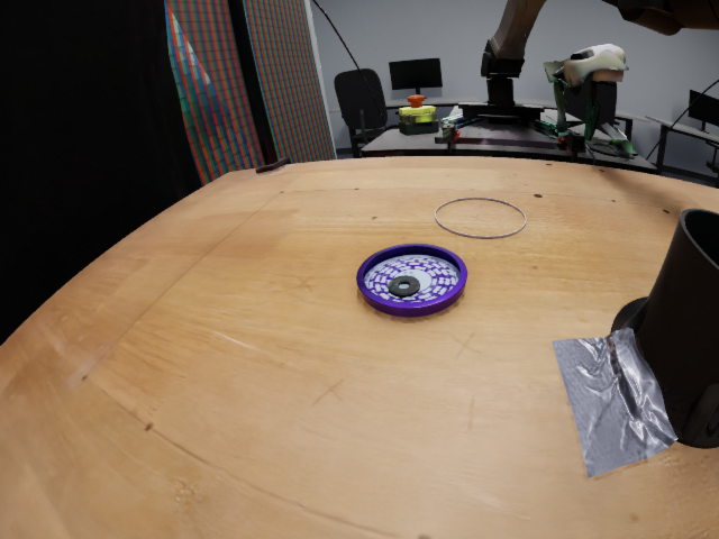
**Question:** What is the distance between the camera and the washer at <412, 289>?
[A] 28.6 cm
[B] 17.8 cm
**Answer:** [B]

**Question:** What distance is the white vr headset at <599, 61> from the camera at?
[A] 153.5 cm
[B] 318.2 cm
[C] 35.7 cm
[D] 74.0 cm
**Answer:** [C]

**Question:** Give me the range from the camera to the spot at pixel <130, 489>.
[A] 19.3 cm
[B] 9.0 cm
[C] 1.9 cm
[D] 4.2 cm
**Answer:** [B]

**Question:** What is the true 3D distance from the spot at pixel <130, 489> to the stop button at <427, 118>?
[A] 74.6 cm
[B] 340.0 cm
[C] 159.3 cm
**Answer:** [A]

